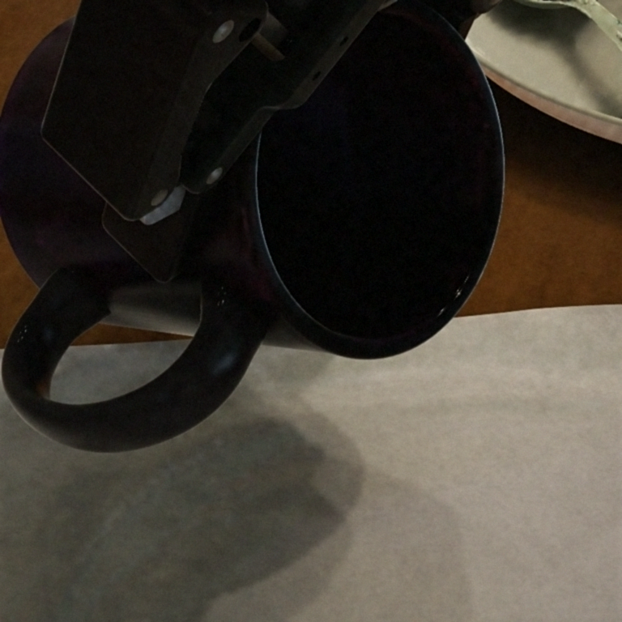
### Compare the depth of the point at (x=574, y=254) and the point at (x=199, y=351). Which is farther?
The point at (x=574, y=254)

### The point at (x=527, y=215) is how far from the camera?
0.645 m

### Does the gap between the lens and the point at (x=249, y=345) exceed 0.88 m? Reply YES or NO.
NO

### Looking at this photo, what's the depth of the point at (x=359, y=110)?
0.534 m

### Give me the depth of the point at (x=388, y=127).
0.529 m

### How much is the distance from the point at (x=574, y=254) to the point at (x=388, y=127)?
0.121 m

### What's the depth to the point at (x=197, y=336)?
0.468 m

